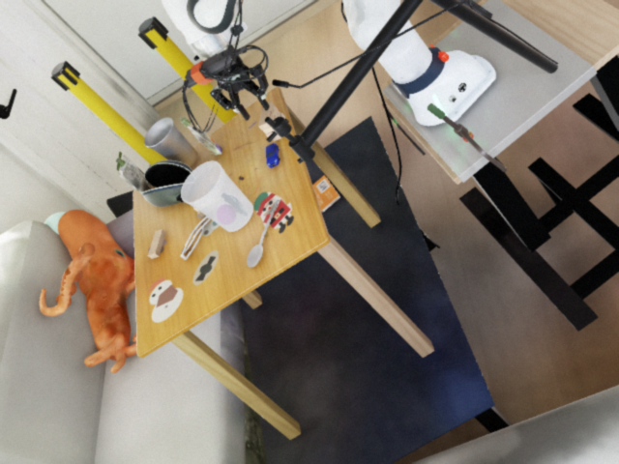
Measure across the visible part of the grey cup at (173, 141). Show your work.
Real span: about 14.1 cm
Edges: (150, 127), (197, 156)
Span in the image = sqrt((197 - 150)^2 + (156 - 127)^2) = 55 px
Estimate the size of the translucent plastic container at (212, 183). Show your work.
Real span: about 16.9 cm
Edges: (191, 172), (244, 225)
Span in the image = sqrt((244 - 191)^2 + (225 - 172)^2) = 75 px
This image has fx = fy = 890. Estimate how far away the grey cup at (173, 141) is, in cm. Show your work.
Distance from the camera = focal length * real span / span in the image = 890 * 14.1 / 55 = 228.2 cm
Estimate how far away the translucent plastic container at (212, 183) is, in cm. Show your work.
Distance from the camera = focal length * real span / span in the image = 890 * 16.9 / 75 = 200.5 cm
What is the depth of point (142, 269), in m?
2.187
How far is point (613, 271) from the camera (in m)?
2.358
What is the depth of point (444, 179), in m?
3.229
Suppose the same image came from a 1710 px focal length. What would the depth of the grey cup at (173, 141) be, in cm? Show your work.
Distance from the camera = focal length * real span / span in the image = 1710 * 14.1 / 55 = 438.4 cm
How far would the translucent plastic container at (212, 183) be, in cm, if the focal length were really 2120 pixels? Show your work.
Distance from the camera = focal length * real span / span in the image = 2120 * 16.9 / 75 = 477.7 cm
